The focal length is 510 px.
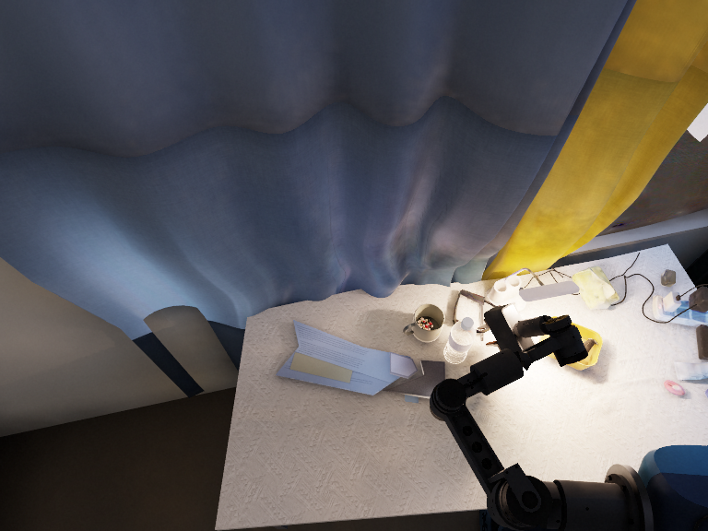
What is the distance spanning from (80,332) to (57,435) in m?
0.862

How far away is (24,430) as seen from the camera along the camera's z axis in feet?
6.883

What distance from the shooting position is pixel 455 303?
153.1 centimetres

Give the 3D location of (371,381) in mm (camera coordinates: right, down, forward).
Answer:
(50, 324, 1420)

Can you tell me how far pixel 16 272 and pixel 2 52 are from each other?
2.419 feet

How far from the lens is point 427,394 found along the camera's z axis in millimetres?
1396

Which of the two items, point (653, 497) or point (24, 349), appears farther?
point (24, 349)

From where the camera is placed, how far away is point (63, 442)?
209.2cm

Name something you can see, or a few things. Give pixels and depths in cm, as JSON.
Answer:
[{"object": "white desk lamp", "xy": [510, 287], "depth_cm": 151.0}, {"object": "dark notebook", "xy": [424, 388], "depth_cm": 140.4}, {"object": "clear water bottle", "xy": [456, 341], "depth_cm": 132.5}, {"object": "papers", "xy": [354, 362], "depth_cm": 144.7}, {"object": "yellow-green tissue pack", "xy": [587, 282], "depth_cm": 153.0}, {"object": "cream mug", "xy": [418, 332], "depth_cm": 145.3}]

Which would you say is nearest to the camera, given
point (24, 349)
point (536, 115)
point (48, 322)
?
point (536, 115)

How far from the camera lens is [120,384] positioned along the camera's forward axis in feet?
6.306

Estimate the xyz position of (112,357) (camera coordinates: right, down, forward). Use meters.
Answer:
(-0.818, 0.310, 1.716)

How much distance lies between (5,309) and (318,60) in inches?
44.50

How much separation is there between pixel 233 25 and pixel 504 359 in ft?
2.759

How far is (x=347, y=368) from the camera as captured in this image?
1.440m

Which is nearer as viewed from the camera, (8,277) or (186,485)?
(8,277)

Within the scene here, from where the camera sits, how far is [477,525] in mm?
1912

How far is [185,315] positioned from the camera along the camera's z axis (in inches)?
62.43
